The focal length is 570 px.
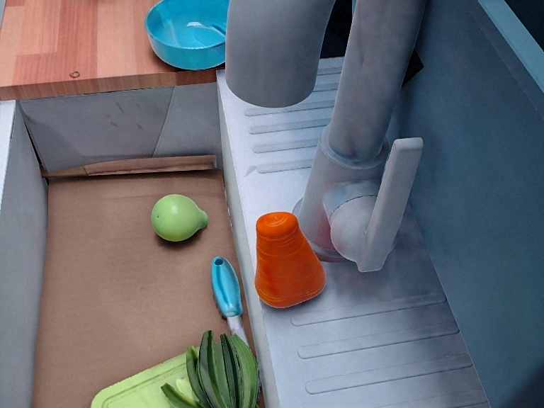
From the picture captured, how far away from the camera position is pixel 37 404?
14.27 inches

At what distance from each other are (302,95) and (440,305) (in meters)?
0.185

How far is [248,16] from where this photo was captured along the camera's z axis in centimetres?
14.2

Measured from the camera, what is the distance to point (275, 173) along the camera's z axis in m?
0.362

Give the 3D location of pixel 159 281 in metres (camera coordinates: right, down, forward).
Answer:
(-0.085, 0.059, 0.427)

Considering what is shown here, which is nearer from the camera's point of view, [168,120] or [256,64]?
[256,64]

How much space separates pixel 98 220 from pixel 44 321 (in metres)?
0.099

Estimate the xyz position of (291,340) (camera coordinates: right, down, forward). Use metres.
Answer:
(0.010, 0.070, 0.289)

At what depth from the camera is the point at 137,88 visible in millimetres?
428

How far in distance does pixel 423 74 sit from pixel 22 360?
29.4cm

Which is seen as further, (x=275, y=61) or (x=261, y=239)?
(x=261, y=239)

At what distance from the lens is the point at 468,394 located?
0.891 feet

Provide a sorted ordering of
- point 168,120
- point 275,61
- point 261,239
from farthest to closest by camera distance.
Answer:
point 168,120, point 261,239, point 275,61

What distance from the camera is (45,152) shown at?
45.9 centimetres

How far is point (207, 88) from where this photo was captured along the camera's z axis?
1.452 feet

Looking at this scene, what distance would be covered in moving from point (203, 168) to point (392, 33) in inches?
11.67

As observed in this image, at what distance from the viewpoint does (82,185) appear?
48.4 centimetres
